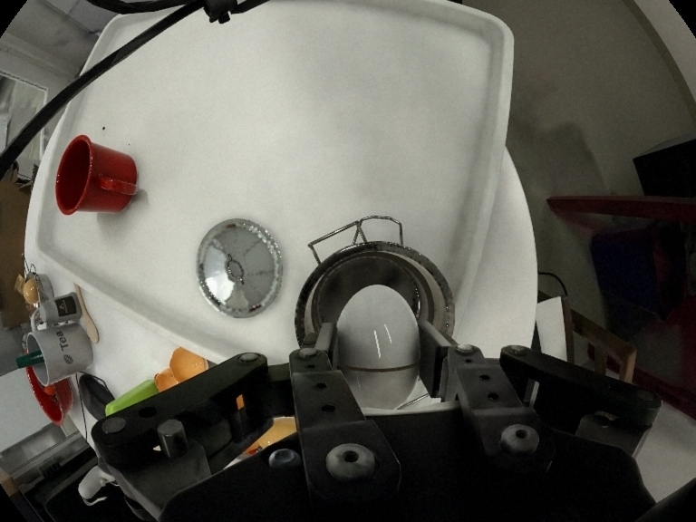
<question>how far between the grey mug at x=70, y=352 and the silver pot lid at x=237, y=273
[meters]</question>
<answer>around 0.325m</answer>
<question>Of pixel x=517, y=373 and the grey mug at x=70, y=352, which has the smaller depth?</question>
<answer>pixel x=517, y=373</answer>
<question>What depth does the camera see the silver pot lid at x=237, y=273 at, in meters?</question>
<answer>around 0.267m</answer>
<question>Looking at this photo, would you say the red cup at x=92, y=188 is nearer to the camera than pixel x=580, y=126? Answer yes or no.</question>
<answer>yes</answer>
